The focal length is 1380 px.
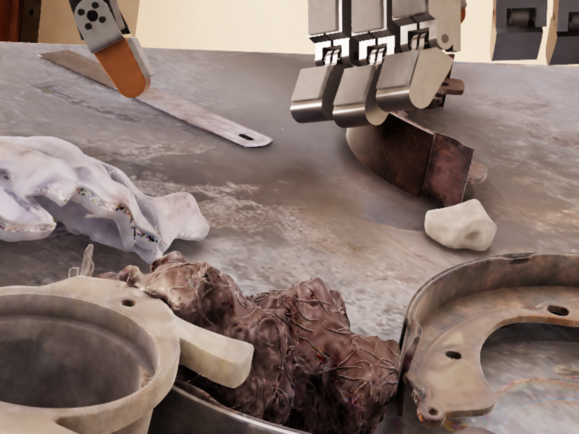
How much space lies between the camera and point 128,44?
75.5 centimetres

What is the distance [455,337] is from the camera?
0.580 meters

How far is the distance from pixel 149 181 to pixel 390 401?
0.232 metres

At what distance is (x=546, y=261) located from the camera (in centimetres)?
64.0

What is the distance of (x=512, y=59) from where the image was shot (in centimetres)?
87.1

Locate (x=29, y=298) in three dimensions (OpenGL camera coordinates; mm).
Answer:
(-90, -28, -481)

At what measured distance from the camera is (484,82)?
40.75 inches

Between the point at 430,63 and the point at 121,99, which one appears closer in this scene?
the point at 430,63

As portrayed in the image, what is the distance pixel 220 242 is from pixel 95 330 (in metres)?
0.204

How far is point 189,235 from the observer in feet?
2.132

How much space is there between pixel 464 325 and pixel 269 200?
7.20 inches

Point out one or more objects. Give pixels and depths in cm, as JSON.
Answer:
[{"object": "flat metal strip", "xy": [215, 123], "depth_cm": 83.6}, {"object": "rusty brown brake shoe", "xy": [442, 175], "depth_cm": 77.2}, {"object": "white dirty rag", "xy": [7, 187], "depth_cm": 57.9}]

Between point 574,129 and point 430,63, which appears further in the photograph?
point 574,129

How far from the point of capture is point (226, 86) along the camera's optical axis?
916 millimetres

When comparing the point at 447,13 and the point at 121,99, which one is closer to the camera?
the point at 447,13

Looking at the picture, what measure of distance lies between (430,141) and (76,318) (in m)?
0.332

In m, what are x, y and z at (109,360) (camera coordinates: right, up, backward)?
(-0.062, -0.050, -0.478)

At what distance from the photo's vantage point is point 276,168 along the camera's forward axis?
78.9 centimetres
